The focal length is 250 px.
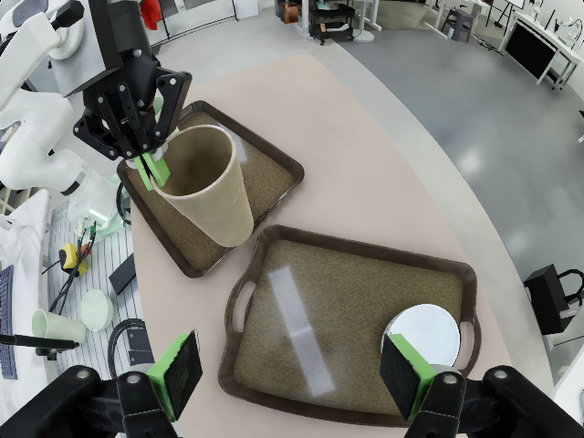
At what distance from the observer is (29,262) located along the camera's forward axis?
52.7cm

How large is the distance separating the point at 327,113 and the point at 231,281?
429 millimetres

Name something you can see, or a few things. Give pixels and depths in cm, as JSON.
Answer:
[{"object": "emergency stop button", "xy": [67, 259], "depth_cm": 51.0}, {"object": "green bowl", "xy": [91, 312], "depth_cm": 50.5}, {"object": "brown cup", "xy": [218, 173], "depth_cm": 30.0}, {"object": "flat black bar", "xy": [124, 270], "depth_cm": 56.9}]

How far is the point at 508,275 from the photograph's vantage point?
117.7 cm

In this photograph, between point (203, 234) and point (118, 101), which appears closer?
point (118, 101)

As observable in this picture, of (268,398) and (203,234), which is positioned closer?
(268,398)

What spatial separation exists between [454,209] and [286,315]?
1497 mm

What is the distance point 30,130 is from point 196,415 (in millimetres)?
666

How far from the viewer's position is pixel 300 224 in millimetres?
441

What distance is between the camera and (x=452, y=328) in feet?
0.932

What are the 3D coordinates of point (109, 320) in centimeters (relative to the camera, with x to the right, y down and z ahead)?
(-46.3, 25.7, 48.0)

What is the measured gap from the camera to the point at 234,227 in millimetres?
291

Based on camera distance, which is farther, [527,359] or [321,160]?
[527,359]

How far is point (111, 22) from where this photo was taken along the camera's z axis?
0.109m

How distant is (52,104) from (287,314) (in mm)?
673

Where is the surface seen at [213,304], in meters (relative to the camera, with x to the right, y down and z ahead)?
(-0.130, 0.142, 0.389)

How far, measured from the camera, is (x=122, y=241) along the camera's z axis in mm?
618

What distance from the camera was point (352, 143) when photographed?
0.512 m
